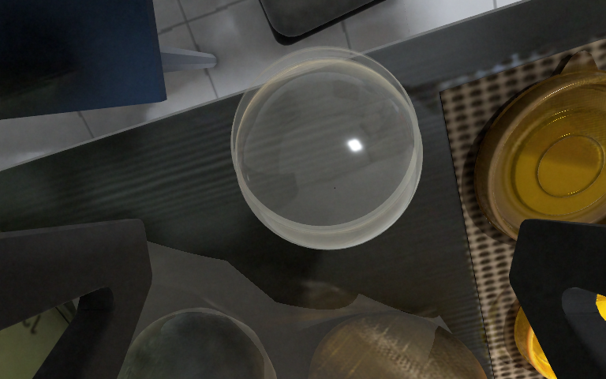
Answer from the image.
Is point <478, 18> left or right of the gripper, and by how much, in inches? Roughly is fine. right 2
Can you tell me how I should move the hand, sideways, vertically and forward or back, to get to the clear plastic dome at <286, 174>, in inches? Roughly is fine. left 0, up 0 and forward 1
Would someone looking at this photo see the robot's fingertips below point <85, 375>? no
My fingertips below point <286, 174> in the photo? yes
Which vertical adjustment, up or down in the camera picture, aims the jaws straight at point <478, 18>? up
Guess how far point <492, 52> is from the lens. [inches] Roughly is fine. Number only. 5
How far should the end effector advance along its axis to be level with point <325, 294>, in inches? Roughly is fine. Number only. 3
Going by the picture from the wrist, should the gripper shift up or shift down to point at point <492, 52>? up
